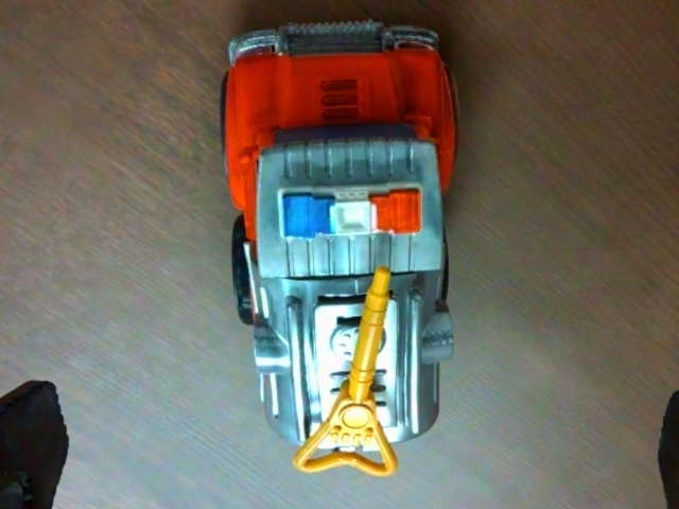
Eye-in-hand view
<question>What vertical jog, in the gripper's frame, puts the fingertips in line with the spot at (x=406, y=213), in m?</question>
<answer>0.012m up</answer>
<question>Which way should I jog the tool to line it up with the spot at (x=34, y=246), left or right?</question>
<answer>left</answer>
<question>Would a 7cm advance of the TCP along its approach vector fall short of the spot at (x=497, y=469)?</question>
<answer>yes</answer>
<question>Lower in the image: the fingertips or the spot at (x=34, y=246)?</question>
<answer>the fingertips</answer>
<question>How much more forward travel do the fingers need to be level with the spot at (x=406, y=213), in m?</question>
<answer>0.045m</answer>
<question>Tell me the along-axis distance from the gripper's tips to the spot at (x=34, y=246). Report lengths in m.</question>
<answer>0.103m</answer>
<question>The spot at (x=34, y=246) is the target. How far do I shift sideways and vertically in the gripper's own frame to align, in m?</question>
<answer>0.102m left; 0.032m down</answer>
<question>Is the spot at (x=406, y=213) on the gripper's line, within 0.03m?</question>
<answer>yes</answer>
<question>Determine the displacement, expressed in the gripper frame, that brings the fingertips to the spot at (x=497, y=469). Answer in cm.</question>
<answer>5.6cm right; 13.2cm down; 10.5cm forward</answer>
